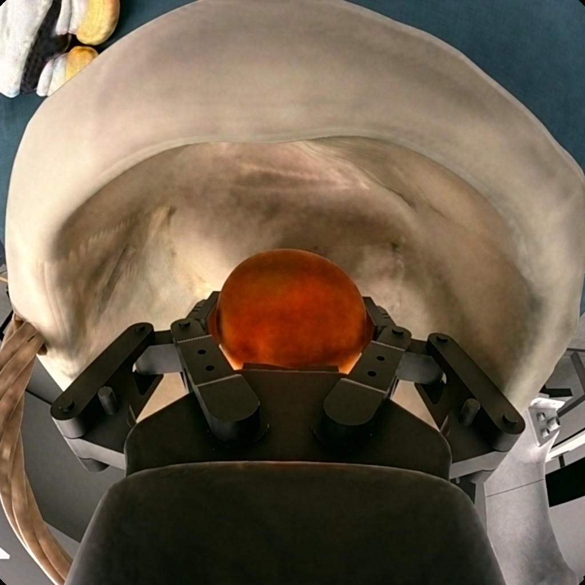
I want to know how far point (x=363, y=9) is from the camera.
1.7 cm
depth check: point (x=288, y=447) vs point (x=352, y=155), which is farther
Point (x=352, y=155)
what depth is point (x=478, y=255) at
6.5 cm
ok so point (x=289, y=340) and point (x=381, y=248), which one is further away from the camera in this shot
Point (x=381, y=248)
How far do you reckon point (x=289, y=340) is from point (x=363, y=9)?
9.8 cm
